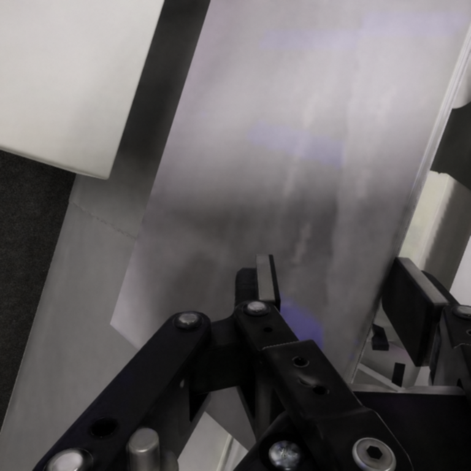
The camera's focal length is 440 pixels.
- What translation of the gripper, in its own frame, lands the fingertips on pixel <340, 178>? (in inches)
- Using the gripper's own axes, the move from the fingertips to pixel <340, 178> is 0.2 inches right, 1.4 inches up and 0.7 inches forward.
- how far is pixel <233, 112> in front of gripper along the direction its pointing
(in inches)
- 3.1 inches ahead.
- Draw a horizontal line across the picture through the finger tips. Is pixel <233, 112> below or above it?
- In the picture, pixel <233, 112> is above the finger tips.
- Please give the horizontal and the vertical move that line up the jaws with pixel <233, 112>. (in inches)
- 1.4 inches left and 2.1 inches up to line up with pixel <233, 112>.
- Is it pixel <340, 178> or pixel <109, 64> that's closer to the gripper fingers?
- Nearer: pixel <340, 178>
